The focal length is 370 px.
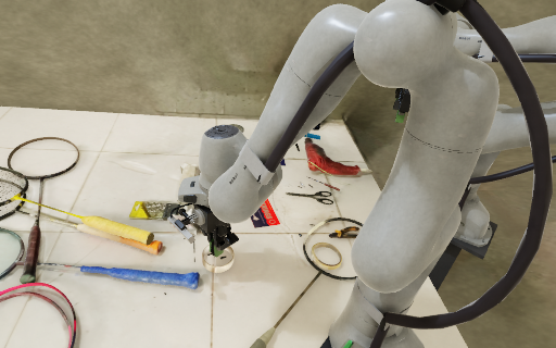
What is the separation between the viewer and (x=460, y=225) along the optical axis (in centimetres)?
117.3

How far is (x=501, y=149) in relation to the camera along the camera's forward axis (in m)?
0.991

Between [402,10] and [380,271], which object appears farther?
[380,271]

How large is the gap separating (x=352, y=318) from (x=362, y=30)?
551mm

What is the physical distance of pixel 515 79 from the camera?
42.9 cm

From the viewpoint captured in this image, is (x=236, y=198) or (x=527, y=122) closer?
(x=527, y=122)

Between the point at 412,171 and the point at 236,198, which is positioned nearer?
the point at 412,171

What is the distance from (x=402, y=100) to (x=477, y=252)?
512mm

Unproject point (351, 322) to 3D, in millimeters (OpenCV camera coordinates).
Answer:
(148, 298, 754)

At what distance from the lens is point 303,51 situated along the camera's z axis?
55.1cm

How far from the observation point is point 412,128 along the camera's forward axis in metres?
0.530

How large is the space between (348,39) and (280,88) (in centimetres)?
13.3

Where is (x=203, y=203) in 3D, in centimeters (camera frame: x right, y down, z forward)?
(-16.2, 6.5, 81.6)

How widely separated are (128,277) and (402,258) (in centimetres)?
64.3

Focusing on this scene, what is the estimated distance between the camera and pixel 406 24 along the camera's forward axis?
416 mm

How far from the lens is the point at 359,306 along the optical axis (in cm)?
72.0

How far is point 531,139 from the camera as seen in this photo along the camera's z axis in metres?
0.447

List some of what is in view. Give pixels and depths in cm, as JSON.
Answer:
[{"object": "dark red racket handle", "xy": [28, 273], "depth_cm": 83.1}, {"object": "beige tape roll", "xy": [230, 249], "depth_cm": 99.5}, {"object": "orange grip racket", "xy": [151, 247], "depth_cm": 96.0}, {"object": "olive-yellow tape roll", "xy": [336, 250], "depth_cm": 105.5}, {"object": "red drill", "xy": [314, 151], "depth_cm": 139.0}, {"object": "yellow grip racket", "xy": [140, 234], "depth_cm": 94.2}]
